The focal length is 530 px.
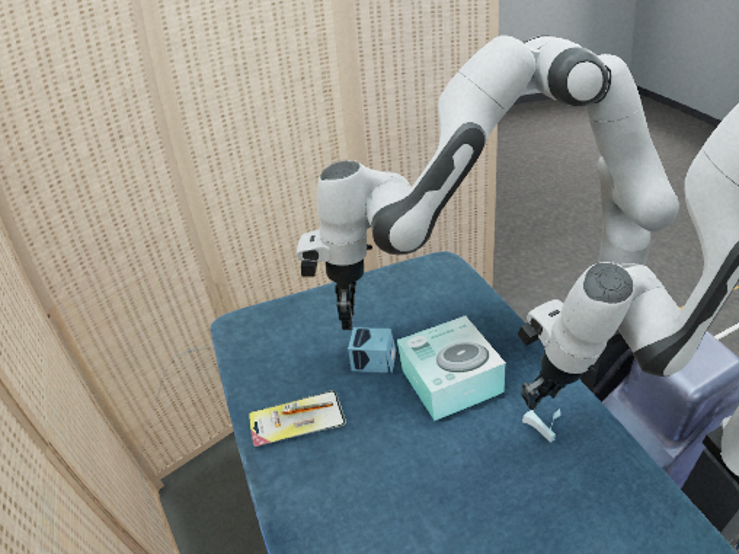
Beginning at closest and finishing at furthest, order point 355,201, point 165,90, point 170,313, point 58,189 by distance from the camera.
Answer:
point 355,201, point 58,189, point 165,90, point 170,313

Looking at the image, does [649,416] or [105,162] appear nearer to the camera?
[649,416]

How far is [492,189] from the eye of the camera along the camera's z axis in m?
1.88

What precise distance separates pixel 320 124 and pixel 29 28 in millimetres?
884

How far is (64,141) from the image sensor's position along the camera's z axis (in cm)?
112.8

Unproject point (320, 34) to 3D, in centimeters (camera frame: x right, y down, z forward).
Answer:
(-15.3, -69.2, 141.3)

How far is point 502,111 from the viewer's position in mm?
844

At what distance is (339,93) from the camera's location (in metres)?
1.54

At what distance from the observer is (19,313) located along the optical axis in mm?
1010

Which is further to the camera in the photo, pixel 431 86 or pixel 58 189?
pixel 431 86

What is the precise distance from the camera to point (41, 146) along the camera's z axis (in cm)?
109.0

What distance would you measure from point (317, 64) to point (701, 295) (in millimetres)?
1225

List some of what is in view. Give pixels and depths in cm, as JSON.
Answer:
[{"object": "light blue speaker box", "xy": [378, 346], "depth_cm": 111.8}]

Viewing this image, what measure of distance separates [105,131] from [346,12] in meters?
0.75

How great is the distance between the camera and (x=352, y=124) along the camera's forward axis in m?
1.61

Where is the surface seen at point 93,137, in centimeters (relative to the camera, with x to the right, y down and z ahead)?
(-69.4, -34.0, 117.7)

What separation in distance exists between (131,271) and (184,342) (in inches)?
12.57

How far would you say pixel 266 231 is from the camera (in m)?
1.63
